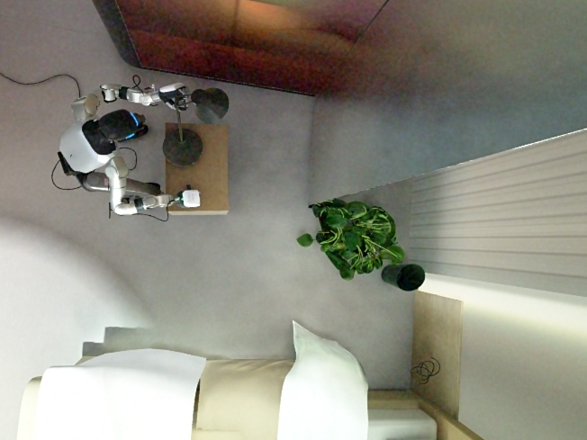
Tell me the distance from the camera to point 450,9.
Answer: 1.2 meters
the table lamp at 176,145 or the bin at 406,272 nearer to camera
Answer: The table lamp
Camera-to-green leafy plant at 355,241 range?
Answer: 2.4 meters
